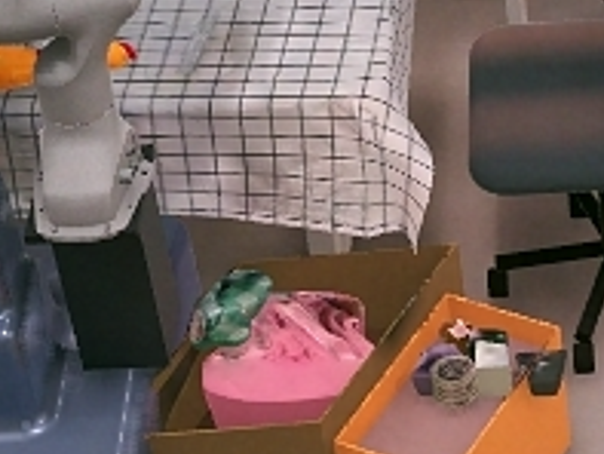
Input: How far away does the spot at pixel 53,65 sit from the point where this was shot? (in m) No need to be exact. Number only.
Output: 4.0
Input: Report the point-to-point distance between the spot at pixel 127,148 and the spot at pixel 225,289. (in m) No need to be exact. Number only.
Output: 0.5
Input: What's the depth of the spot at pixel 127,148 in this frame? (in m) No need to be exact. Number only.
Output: 4.1
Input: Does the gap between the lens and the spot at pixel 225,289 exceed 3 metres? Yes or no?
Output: Yes.
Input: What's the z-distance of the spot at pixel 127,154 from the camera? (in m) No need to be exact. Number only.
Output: 4.1
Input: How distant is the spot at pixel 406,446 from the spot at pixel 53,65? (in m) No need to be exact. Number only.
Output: 0.8
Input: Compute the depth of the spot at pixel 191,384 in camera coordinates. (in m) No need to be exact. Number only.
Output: 4.4
